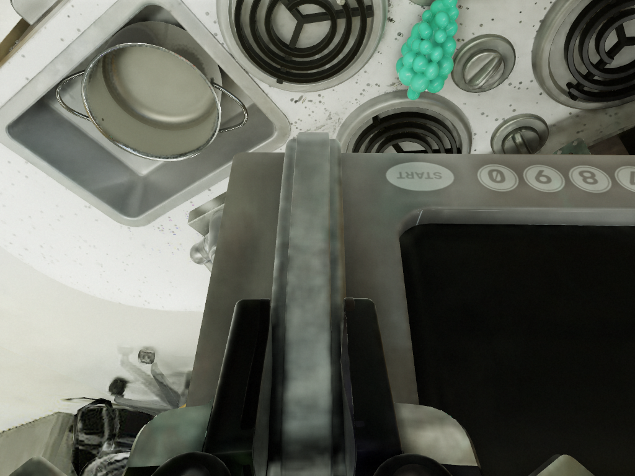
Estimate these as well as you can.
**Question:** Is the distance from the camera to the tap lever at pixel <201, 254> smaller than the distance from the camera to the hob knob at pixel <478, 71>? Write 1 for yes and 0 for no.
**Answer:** 0

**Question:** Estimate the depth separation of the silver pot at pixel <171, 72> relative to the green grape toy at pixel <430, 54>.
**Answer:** 12.5 centimeters

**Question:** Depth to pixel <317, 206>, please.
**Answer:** 12.8 centimeters

